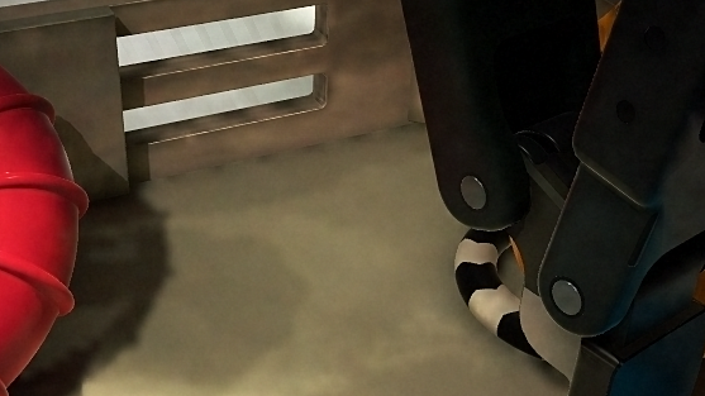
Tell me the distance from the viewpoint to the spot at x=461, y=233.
0.259 m

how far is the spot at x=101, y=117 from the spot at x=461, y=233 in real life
0.093 m

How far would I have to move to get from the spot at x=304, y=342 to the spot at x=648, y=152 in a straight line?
0.126 m

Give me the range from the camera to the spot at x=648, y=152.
0.109 m

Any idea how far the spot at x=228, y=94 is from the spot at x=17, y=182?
0.140 m

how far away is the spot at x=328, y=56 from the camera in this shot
0.280 m

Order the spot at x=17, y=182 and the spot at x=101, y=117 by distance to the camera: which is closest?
the spot at x=17, y=182

